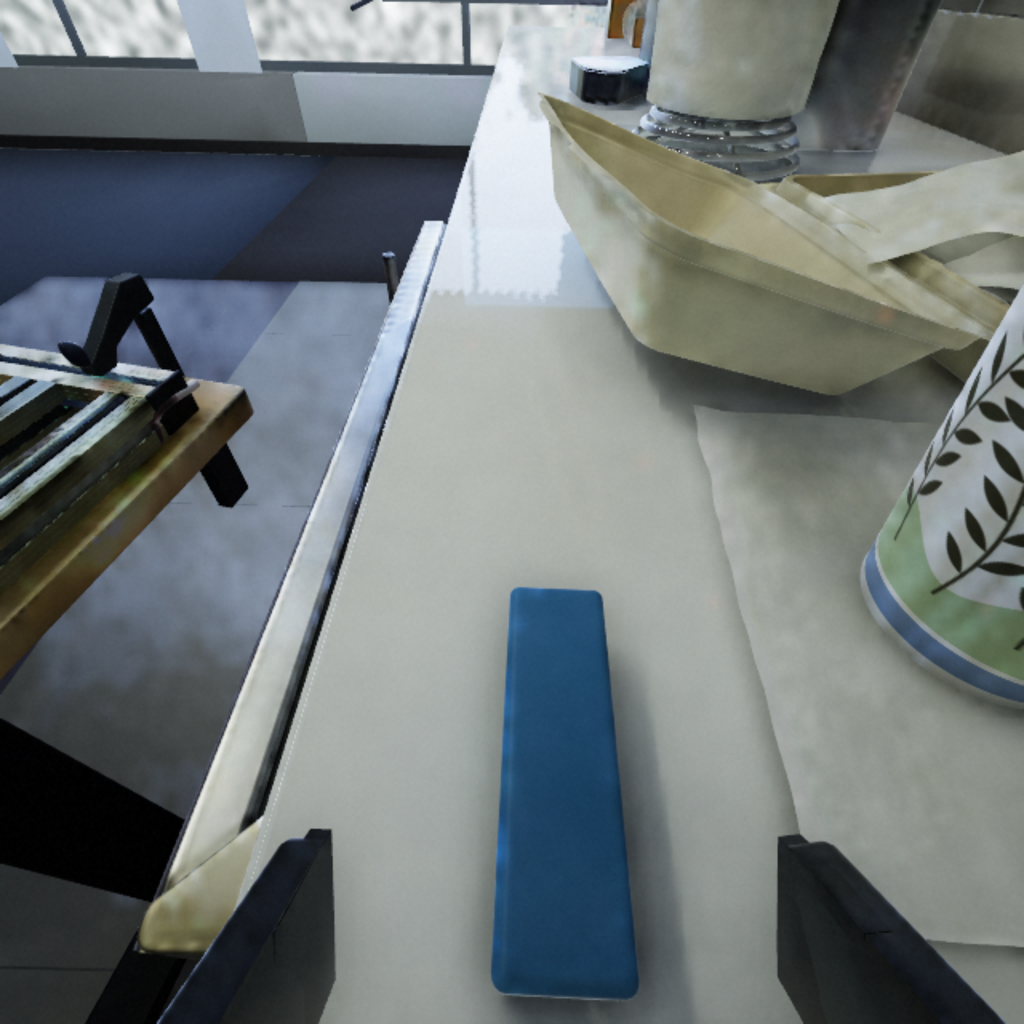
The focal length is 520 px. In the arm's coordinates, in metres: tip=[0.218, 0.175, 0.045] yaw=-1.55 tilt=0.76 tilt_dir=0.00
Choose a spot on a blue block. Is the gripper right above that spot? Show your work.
Blue block: pixel (573, 767)
Where the gripper would land: (545, 887)
Offset right in the image ≈ 0.006 m
Offset up in the image ≈ 0.020 m
Image right, in the arm's axes = (cos(yaw), sin(yaw)) = (cos(-1.55), sin(-1.55)) = (0.021, -1.000)
Image up, in the arm's axes = (-sin(yaw), cos(yaw)) = (1.000, 0.021)
Move = offset right * image right + offset up * image up = 0.006 * (0.021, -1.000) + 0.020 * (1.000, 0.021) = (0.020, -0.006) m
New position = tip + move = (0.218, 0.175) + (0.020, -0.006) = (0.238, 0.169) m
Distance to move = sqrt(0.020^2 + (-0.006)^2) = 0.021 m
Lined up (within 0.02 m)? 0.021 >= 0.02, so no
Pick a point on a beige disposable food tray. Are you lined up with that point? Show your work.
Beige disposable food tray: pixel (706, 272)
Where the gripper would land: (545, 887)
Offset right in the image ≈ 0.057 m
Offset up in the image ≈ 0.159 m
Image right, in the arm's axes = (cos(yaw), sin(yaw)) = (cos(-1.55), sin(-1.55)) = (0.021, -1.000)
Image up, in the arm's axes = (-sin(yaw), cos(yaw)) = (1.000, 0.021)
Move = offset right * image right + offset up * image up = 0.057 * (0.021, -1.000) + 0.159 * (1.000, 0.021) = (0.160, -0.054) m
New position = tip + move = (0.218, 0.175) + (0.160, -0.054) = (0.378, 0.121) m
Distance to move = sqrt(0.160^2 + (-0.054)^2) = 0.169 m
Lined up (within 0.02 m)? 0.169 >= 0.02, so no
